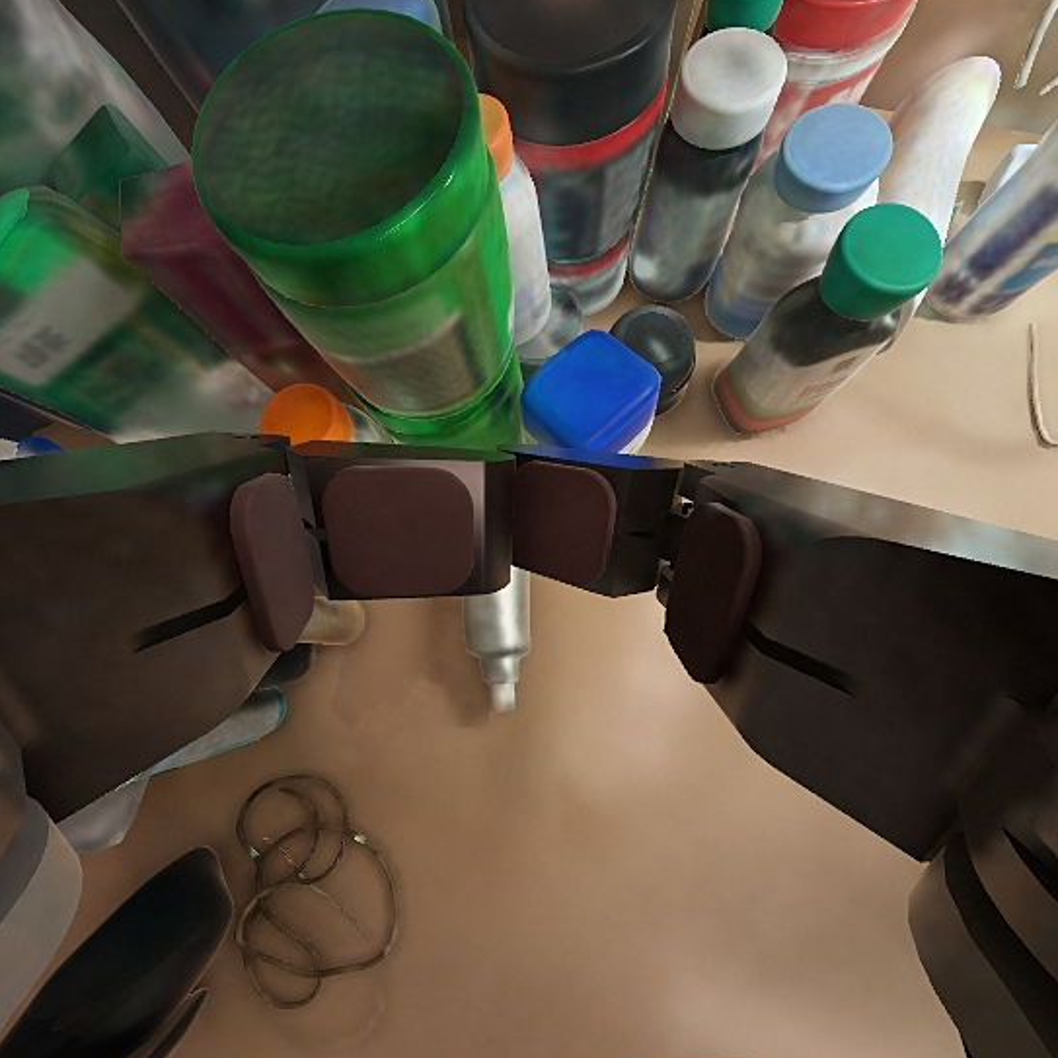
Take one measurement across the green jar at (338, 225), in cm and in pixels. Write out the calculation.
Real size ~ 8.6 cm
Edge pixels: (236, 250), (498, 187)
Apparent size = sqrt((498 - 236)**2 + (250 - 187)**2) = 269 px
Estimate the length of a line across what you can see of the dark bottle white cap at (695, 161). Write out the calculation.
Real size ~ 5.5 cm
Edge pixels: (656, 148), (747, 180)
Apparent size = sqrt((747 - 656)**2 + (180 - 148)**2) = 96 px
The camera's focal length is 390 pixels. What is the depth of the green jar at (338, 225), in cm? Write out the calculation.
Depth = focal length * real size / apparent size = 390 * 8.6 / 269 = 12.5 cm
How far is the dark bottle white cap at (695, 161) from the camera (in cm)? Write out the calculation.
Depth = focal length * real size / apparent size = 390 * 5.5 / 96 = 22.3 cm
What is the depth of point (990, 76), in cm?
23.4
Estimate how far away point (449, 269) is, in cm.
13.0
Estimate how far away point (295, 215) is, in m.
0.116
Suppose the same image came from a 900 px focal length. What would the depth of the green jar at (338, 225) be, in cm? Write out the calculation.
Depth = focal length * real size / apparent size = 900 * 8.6 / 269 = 28.8 cm
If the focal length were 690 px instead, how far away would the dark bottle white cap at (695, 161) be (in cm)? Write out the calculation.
Depth = focal length * real size / apparent size = 690 * 5.5 / 96 = 39.5 cm
